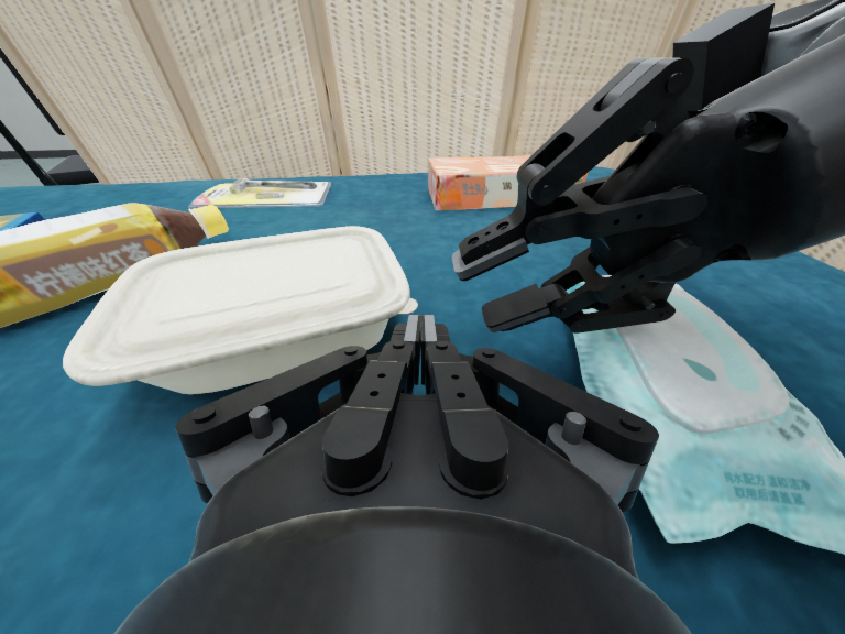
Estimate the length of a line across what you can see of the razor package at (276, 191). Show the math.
Actual size ≈ 19.9 cm
Endpoints: (202, 193), (328, 191)
Size in pixels = sqrt((328 - 202)^2 + (193 - 191)^2) = 126 px
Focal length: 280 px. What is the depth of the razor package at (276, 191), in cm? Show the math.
Depth = focal length * actual size / size in pixels = 280 * 19.9 / 126 = 44.2 cm
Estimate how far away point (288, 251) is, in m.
0.223
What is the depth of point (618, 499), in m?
0.068
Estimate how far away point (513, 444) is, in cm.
6.8
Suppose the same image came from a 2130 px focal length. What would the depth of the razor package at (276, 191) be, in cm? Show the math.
Depth = focal length * actual size / size in pixels = 2130 * 19.9 / 126 = 336.4 cm
